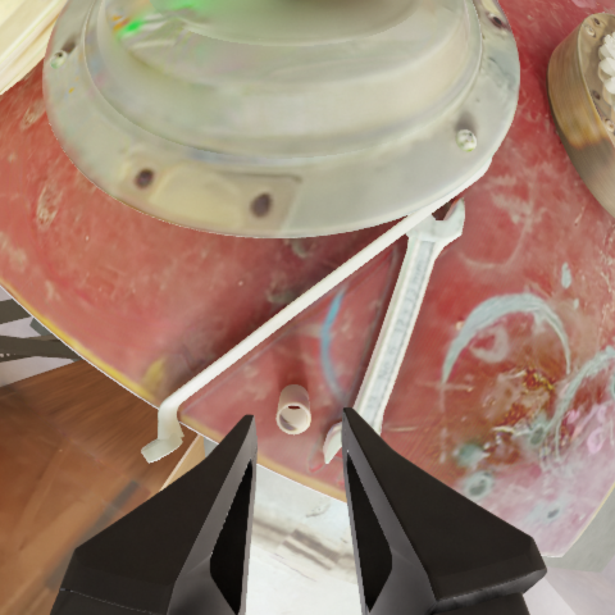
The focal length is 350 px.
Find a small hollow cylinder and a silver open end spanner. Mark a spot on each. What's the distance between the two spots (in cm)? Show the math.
Small hollow cylinder: at (287, 419), depth ≈ 14.0 cm
Silver open end spanner: at (423, 245), depth ≈ 14.8 cm
Difference across the image ≈ 9.4 cm
Depth difference = 14.8 - 14.0 = 0.8 cm
Straight-line distance = sqrt(difference across the image^2 + depth difference^2) = sqrt(9.4^2 + 0.8^2) = 9.4 cm
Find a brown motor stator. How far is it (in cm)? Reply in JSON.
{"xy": [609, 147], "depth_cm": 12.0}
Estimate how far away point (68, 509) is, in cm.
38.4
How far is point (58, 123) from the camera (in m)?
0.090
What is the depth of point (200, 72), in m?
0.078
